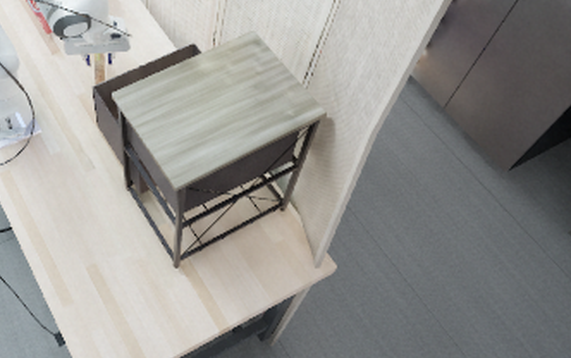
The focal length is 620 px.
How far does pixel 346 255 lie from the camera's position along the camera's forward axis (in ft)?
8.919

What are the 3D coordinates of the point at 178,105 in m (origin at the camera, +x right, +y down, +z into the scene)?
(-0.250, -0.172, 1.418)

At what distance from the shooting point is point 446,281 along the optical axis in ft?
9.018

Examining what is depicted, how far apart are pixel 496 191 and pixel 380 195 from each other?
1.693 feet

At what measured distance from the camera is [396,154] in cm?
303.5

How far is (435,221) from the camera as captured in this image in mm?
2888

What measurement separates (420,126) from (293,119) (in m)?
1.798

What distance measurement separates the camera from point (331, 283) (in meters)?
2.641

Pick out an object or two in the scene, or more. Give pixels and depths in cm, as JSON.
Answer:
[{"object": "drawer chest", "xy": [172, 111], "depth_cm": 140.9}]

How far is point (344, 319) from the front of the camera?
101.33 inches

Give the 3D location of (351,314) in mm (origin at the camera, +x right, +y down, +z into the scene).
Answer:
(247, 535, 2591)

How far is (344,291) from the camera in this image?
263.4 centimetres

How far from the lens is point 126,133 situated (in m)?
1.552

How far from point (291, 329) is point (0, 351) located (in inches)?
44.78
